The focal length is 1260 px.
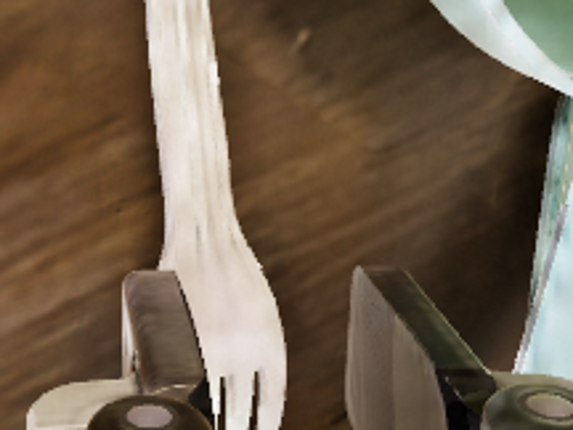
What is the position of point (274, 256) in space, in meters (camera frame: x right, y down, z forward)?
(-0.003, 0.008, 0.250)

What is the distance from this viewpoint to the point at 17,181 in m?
0.227

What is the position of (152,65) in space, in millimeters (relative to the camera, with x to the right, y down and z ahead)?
(-24, -27, 227)

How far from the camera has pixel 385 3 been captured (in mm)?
245

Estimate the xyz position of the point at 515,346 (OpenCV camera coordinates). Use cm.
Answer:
(4.6, 2.7, 27.5)

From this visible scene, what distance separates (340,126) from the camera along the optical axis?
24.8 cm

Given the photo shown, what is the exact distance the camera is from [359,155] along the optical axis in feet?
0.824

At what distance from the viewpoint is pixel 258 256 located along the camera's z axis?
249 millimetres

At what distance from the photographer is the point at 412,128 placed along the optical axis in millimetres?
254

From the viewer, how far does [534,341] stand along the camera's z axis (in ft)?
0.702

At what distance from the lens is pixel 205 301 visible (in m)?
0.233

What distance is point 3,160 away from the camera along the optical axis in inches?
8.85
